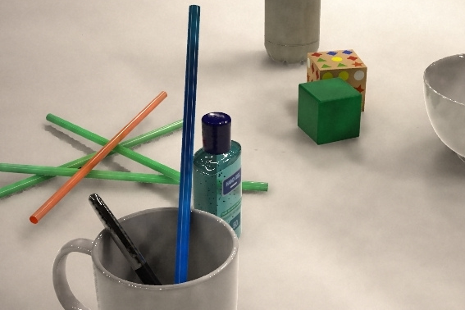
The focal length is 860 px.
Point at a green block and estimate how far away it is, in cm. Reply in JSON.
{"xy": [334, 108], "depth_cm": 86.7}
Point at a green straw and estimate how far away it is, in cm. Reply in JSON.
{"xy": [137, 179], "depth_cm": 78.6}
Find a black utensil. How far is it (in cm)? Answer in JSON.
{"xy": [99, 211], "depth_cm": 54.3}
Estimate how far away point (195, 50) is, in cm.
59.7
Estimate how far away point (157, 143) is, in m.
0.870
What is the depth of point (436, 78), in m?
0.880
